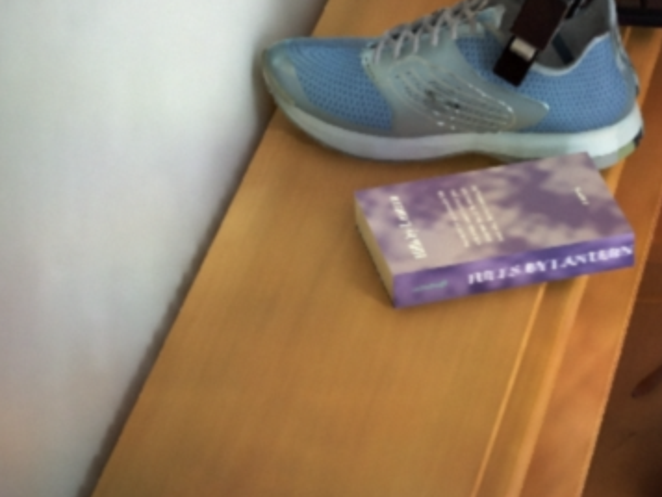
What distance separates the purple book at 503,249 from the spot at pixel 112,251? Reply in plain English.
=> roughly 0.9 feet
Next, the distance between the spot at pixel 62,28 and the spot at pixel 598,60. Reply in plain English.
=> It's about 1.5 feet.
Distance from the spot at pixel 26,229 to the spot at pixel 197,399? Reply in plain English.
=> Looks like 0.8 feet.
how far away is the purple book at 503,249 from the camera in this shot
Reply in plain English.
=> 7.5 feet or so.
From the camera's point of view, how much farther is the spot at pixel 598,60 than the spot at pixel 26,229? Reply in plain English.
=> Roughly 1.2 feet.
